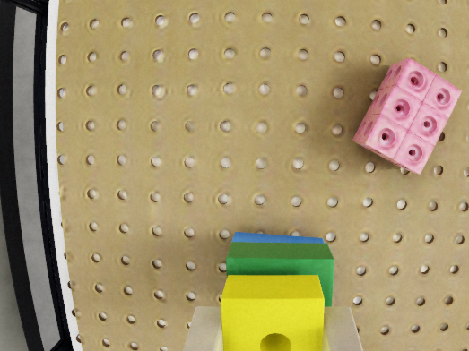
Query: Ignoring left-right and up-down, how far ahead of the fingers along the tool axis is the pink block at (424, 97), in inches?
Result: The gripper's remaining advance to be level with the pink block at (424, 97) is 1.8 in.
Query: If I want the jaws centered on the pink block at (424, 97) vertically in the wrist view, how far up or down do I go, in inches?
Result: On the wrist cam picture, the pink block at (424, 97) is away from where the fingers aim, vertically, by 4.8 in up.
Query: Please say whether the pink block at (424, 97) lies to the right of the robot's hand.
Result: Yep
